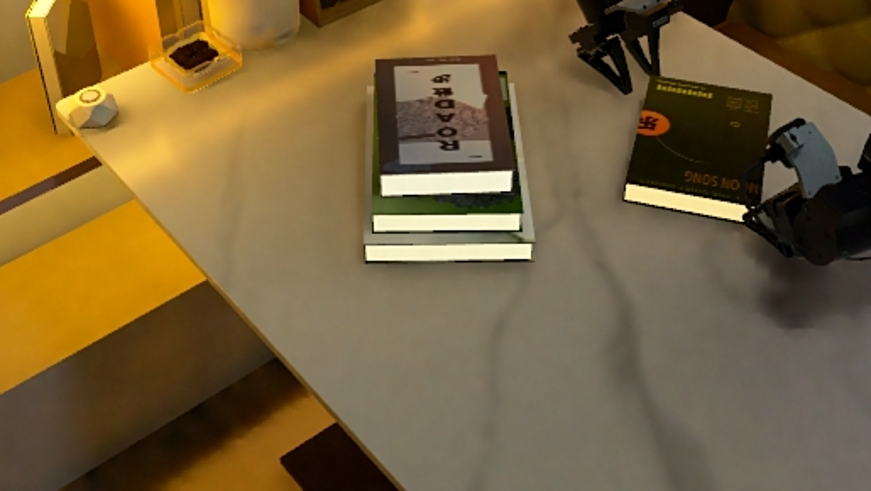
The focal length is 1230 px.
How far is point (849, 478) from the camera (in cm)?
114.2
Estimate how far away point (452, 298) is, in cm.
134.2
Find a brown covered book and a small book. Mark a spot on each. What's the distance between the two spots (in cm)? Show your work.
Brown covered book: pixel (457, 134), depth ≈ 141.1 cm
Small book: pixel (71, 68), depth ≈ 176.2 cm
Gap in the image plane ≈ 52.4 cm
Depth gap = 176.2 − 141.1 = 35.1 cm
Distance = √(gap in the image plane² + depth gap²) = √(52.4² + 35.1²) = 63.1 cm
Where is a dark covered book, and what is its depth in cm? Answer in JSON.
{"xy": [702, 166], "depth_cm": 144.4}
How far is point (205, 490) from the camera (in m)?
2.028
